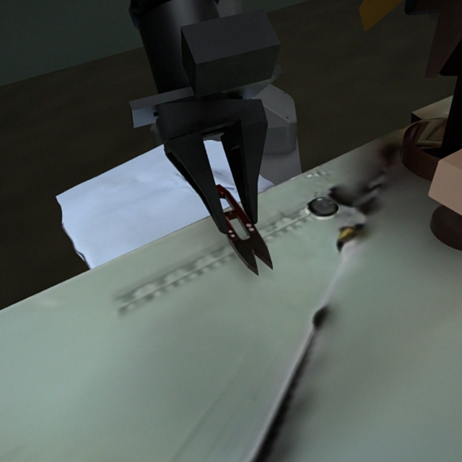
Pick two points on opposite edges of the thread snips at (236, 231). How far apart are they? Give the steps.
Physical span ≈ 2.3 cm
Endpoints: (226, 238), (251, 222)
Apparent span = √((251 - 226)² + (238 - 222)²) = 30 px
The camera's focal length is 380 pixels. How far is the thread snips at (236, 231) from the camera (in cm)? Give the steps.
Distance from the camera = focal length · physical span / apparent span = 380 · 2.3 / 30 = 29.1 cm
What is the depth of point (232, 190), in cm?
56.7
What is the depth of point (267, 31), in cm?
18.1
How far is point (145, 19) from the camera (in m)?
0.248
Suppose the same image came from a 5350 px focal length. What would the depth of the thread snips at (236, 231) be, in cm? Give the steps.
Distance from the camera = focal length · physical span / apparent span = 5350 · 2.3 / 30 = 410.2 cm
